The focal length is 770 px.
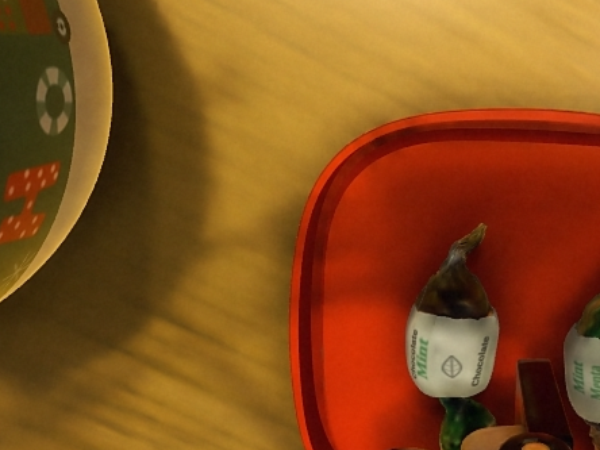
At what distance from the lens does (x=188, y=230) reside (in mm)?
206

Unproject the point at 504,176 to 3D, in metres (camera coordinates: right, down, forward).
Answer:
(0.048, -0.011, 0.176)

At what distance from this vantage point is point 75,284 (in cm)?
21.7

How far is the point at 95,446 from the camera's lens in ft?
0.748

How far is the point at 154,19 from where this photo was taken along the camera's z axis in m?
0.195

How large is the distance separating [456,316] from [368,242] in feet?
0.097

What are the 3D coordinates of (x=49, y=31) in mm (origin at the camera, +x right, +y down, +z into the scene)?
(-42, -33, 146)

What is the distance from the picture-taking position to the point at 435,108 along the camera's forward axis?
18.6 cm

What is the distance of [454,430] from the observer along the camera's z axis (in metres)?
0.181

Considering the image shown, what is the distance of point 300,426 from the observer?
7.81 inches

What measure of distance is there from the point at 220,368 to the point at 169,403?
0.060 feet

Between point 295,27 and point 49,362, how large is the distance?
112 mm

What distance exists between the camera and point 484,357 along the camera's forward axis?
0.574ft

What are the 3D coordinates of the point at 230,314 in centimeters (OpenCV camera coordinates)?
(-1.7, 2.4, 21.0)

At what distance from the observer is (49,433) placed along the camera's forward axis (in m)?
0.230
